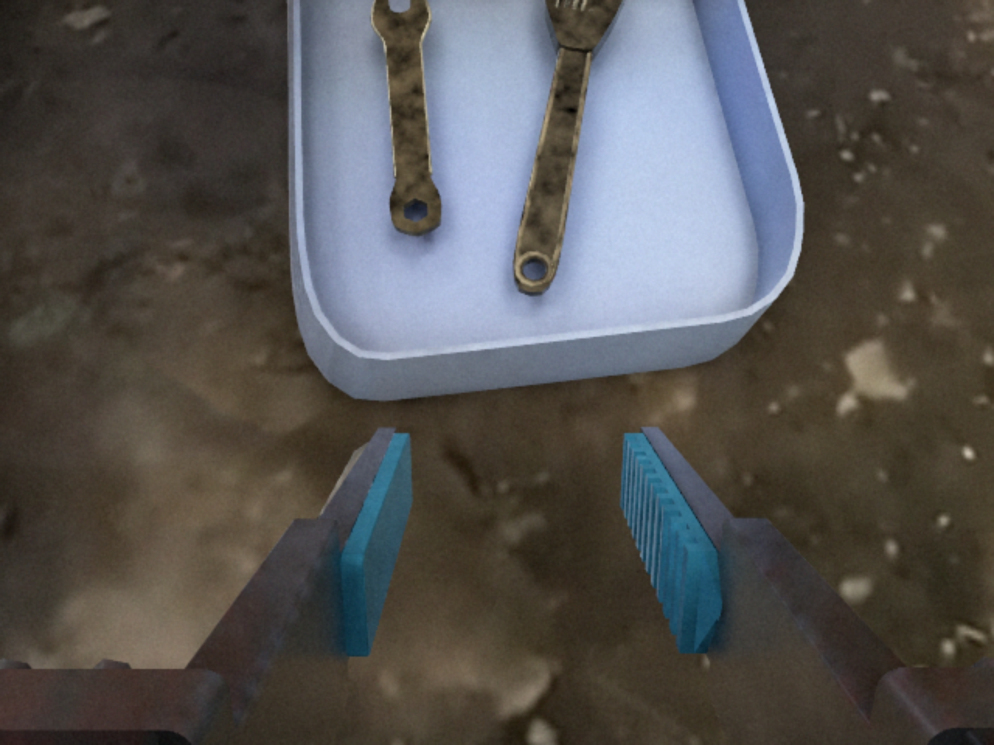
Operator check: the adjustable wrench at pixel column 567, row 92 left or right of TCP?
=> right
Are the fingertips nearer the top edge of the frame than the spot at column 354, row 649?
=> Yes.
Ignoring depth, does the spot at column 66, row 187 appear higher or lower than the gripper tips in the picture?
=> Higher.
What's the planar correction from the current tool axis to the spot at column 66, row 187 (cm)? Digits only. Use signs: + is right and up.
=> -18.6, 5.9
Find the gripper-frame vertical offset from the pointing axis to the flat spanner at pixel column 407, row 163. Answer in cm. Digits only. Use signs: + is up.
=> 6.7
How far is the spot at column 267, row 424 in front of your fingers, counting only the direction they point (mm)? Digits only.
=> 108
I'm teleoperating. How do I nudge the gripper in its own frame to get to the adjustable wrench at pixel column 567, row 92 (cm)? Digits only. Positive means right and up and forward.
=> 2.4, 9.5, 15.3
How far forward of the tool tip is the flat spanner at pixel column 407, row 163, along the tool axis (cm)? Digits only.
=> 13.9
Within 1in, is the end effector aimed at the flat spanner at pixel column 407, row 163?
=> No.
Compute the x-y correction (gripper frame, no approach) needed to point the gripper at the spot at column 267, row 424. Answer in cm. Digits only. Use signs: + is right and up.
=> -9.1, -2.9
